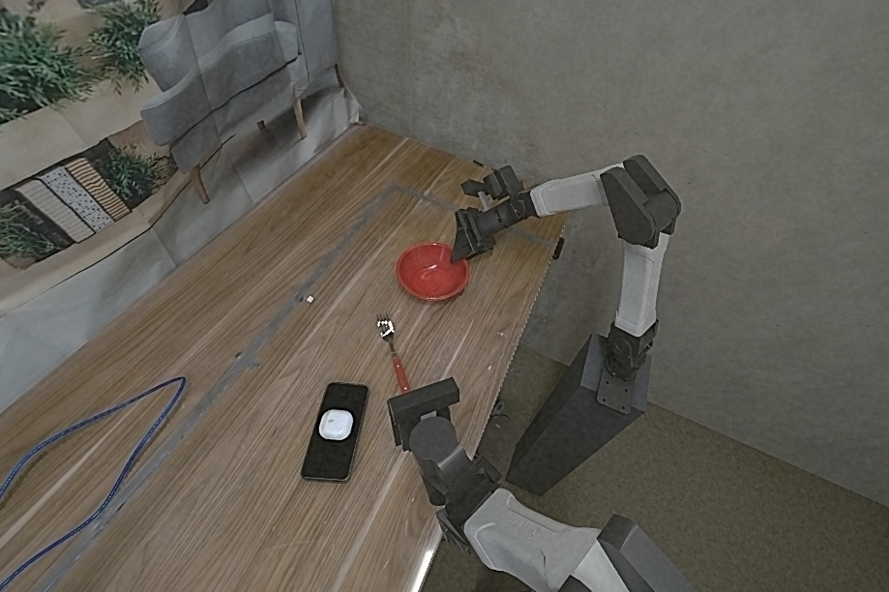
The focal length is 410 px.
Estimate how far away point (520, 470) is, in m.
1.369
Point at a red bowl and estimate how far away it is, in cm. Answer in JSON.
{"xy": [429, 265], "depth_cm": 97.8}
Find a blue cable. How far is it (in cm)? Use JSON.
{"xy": [180, 378], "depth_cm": 72.1}
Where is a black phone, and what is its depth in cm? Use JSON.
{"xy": [340, 453], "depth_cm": 68.4}
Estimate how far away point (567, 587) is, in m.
0.300
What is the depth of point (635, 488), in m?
1.568
